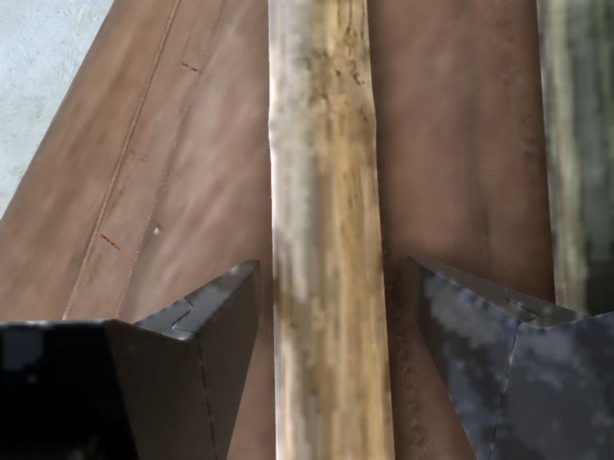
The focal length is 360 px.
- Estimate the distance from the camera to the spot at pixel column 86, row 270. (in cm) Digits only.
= 17
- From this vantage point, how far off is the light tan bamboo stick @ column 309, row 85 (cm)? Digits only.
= 10
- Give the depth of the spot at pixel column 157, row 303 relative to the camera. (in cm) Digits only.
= 15
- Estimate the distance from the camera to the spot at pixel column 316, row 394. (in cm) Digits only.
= 9
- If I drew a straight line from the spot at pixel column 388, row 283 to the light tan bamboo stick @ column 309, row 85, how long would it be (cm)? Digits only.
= 7
